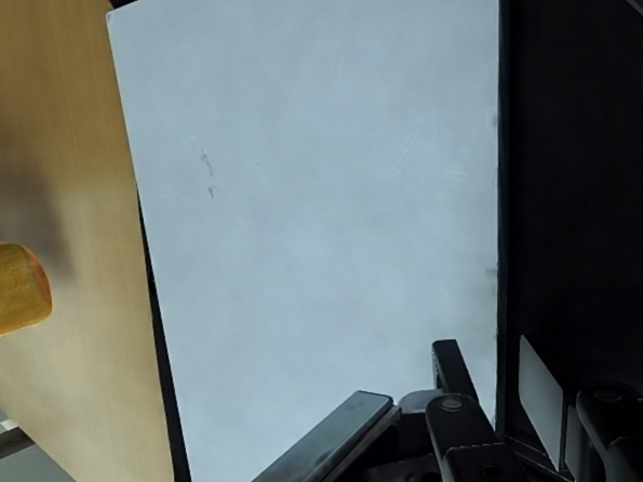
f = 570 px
which of the surface at <536, 200> and the surface at <120, 420> does the camera see from farther away
the surface at <120, 420>
So how far away from us is the surface at <198, 298> in this picture in cm?
28.1 centimetres
What's the difference between how far the surface at <63, 473> is and how far the surface at <611, 374> is from the camera in cm?
61.5 centimetres
Tell me how far into the scene the surface at <173, 213> sits, measured from the camera. In cm, please.
27.9 centimetres
